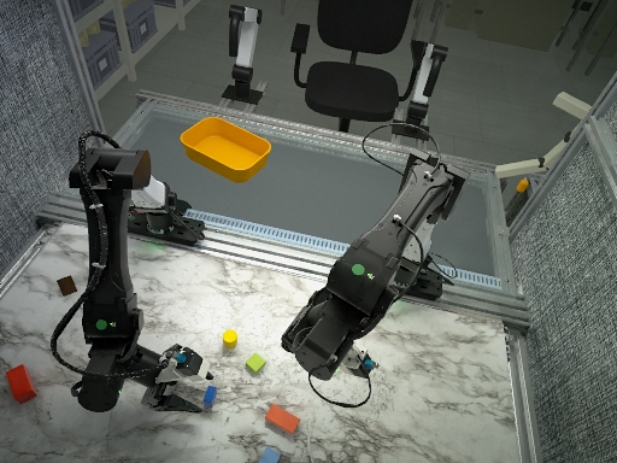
Of the pair the spot at (x=110, y=384) and the red block at (x=23, y=385), the one farther out is the red block at (x=23, y=385).
Of the pair the orange-red block at (x=281, y=415) and the spot at (x=50, y=88), the one farther out is the spot at (x=50, y=88).
Of the pair the spot at (x=295, y=40) and the spot at (x=492, y=298), the one farther out is the spot at (x=295, y=40).
